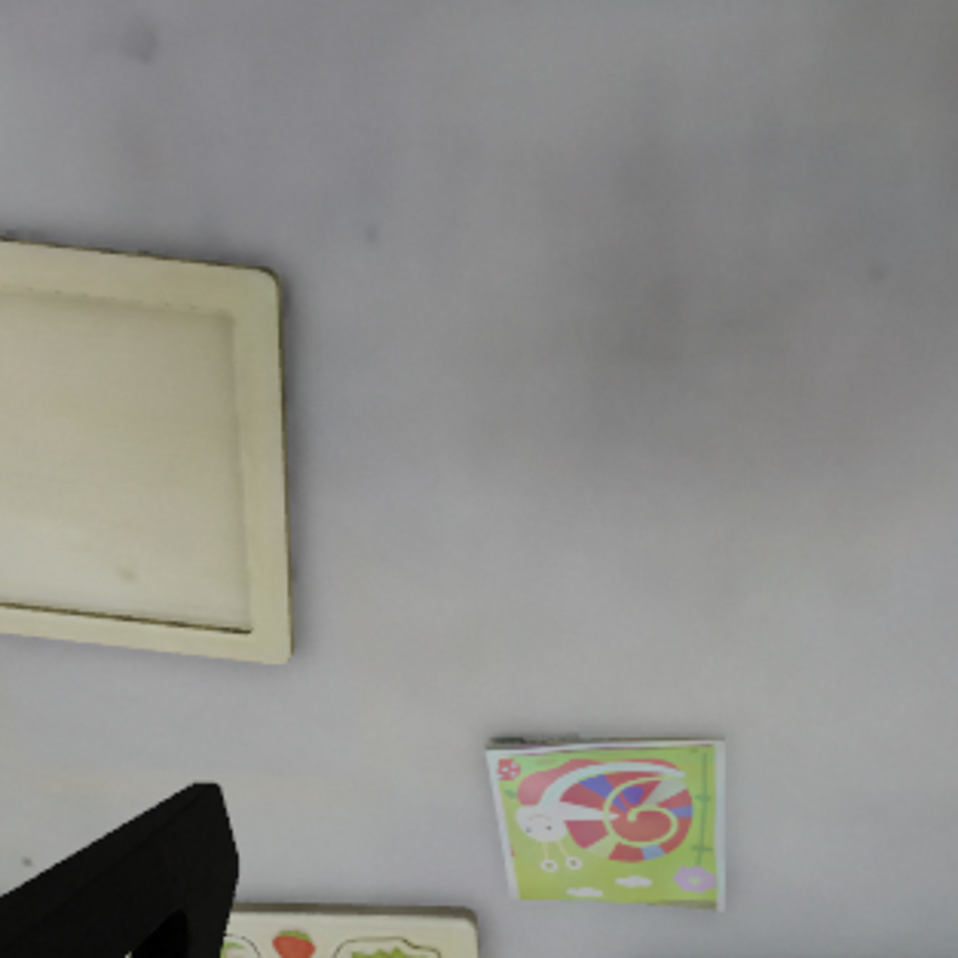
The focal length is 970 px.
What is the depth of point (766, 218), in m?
0.208
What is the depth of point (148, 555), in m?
0.254
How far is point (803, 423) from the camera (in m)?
0.230
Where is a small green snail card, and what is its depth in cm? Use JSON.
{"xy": [668, 791], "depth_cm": 28.7}
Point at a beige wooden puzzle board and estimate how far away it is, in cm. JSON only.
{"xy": [163, 491], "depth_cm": 24.5}
